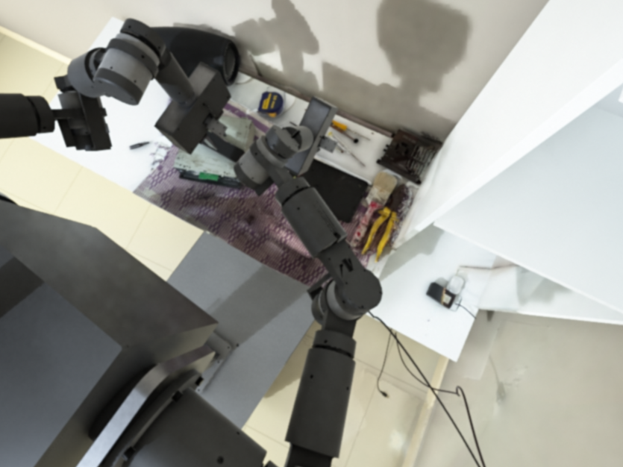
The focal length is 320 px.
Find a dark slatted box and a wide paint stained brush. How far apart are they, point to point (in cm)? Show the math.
Dark slatted box: pixel (402, 150), depth ≈ 80.7 cm
Wide paint stained brush: pixel (377, 199), depth ≈ 80.7 cm
Offset in the image plane ≈ 13.9 cm
Depth offset = 80.7 - 80.7 = 0.0 cm
Straight-line distance = √(offset in the image plane² + depth offset²) = √(13.9² + 0.0²) = 13.9 cm
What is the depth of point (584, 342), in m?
0.701
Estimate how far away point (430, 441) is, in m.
1.201
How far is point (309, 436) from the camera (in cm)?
39.2
